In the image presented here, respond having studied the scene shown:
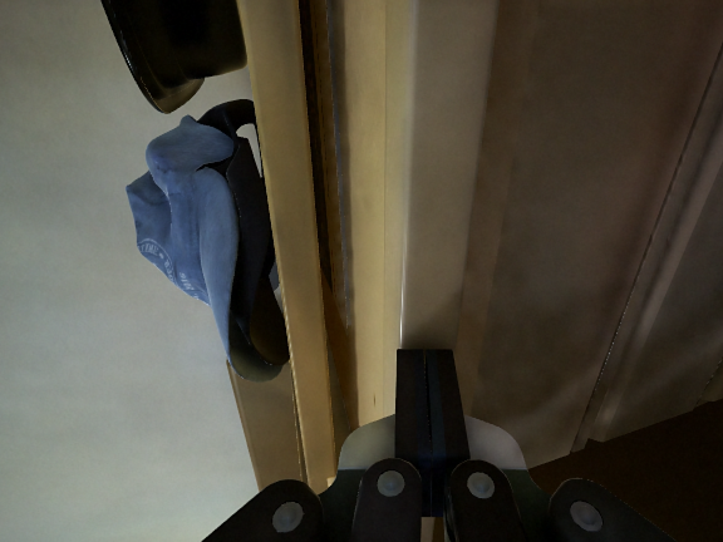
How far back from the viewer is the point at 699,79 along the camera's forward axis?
156 mm

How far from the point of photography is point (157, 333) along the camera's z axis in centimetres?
79.2

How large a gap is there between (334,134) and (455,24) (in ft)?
0.36

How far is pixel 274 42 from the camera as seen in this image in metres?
0.13

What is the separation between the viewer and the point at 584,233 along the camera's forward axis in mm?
182

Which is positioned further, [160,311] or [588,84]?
[160,311]

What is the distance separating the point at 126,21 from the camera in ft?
0.46

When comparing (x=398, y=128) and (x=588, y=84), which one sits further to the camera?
(x=588, y=84)

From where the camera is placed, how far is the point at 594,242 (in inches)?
7.34

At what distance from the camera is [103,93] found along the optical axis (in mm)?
579

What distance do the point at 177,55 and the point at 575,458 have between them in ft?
1.64

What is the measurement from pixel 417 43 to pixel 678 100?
6.74 inches

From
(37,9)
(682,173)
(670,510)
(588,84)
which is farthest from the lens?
(37,9)

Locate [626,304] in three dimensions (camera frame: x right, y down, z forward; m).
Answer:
(0.178, 0.022, 0.220)

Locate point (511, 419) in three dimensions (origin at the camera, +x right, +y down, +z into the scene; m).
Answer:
(0.107, 0.104, 0.242)

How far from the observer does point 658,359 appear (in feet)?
0.85

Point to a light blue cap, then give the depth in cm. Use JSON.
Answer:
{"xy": [170, 196], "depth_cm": 29.5}

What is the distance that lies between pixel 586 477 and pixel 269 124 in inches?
18.12
